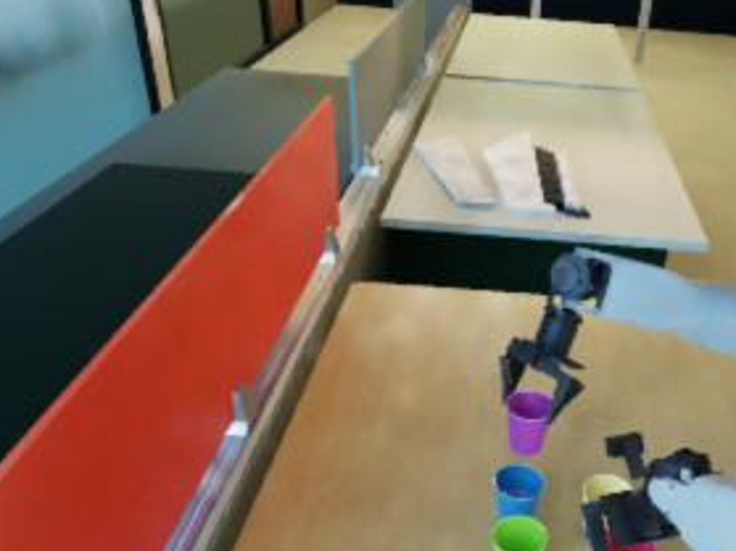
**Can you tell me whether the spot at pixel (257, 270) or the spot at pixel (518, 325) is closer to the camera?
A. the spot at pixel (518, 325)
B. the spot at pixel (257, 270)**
B

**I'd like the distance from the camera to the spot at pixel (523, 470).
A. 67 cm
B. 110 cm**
B

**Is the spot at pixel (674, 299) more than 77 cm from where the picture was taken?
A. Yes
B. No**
A

